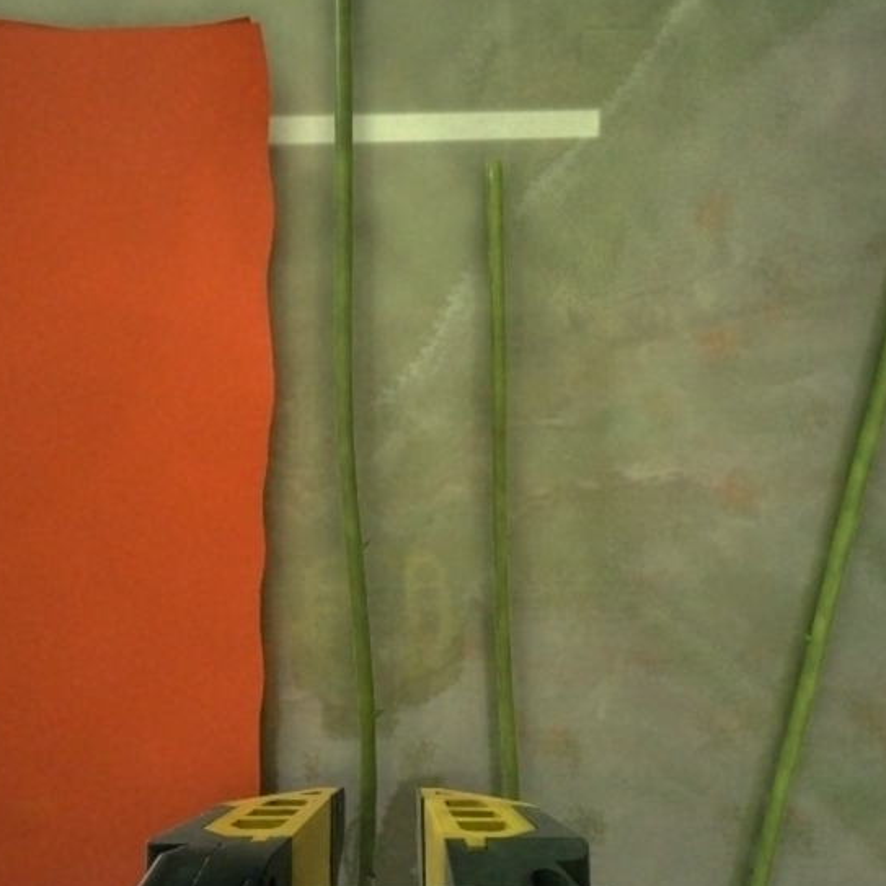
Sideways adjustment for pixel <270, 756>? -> 3.7 centimetres left
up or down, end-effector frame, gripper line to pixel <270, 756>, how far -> 0.3 centimetres up
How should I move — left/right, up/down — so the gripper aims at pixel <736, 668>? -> 12.0 centimetres right; 3.2 centimetres up
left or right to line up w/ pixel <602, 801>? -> Right
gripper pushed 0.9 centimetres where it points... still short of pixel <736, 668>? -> Yes
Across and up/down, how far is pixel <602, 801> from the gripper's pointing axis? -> 7.7 centimetres right; 1.6 centimetres down
